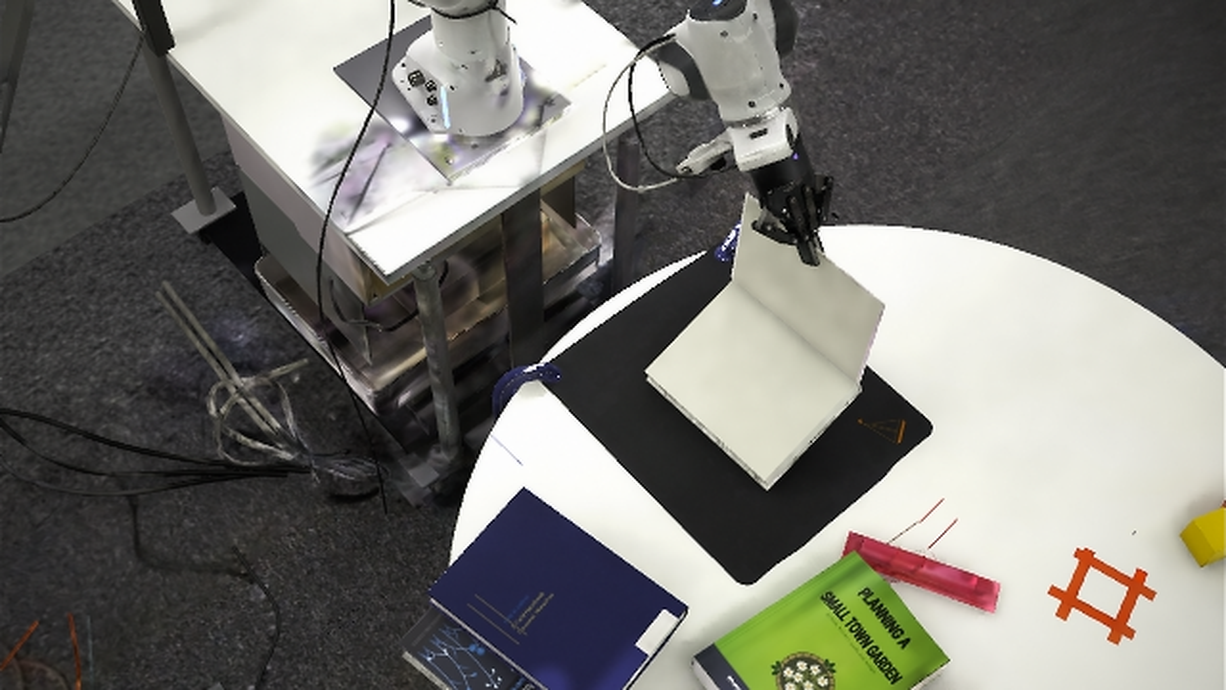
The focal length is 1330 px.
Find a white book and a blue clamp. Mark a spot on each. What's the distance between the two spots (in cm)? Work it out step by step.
White book: pixel (797, 365), depth ≈ 179.1 cm
Blue clamp: pixel (533, 372), depth ≈ 184.1 cm
Offset in the image plane ≈ 35.8 cm
Depth offset = 184.1 − 179.1 = 5.0 cm
Total distance = √(offset in the image plane² + depth offset²) = √(35.8² + 5.0²) = 36.1 cm
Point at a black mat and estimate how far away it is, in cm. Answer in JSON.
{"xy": [610, 386], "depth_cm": 186.8}
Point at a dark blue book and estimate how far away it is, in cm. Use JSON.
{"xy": [441, 650], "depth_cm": 160.3}
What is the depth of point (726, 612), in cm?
168.9
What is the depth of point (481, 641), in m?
1.606
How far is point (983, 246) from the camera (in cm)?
202.4
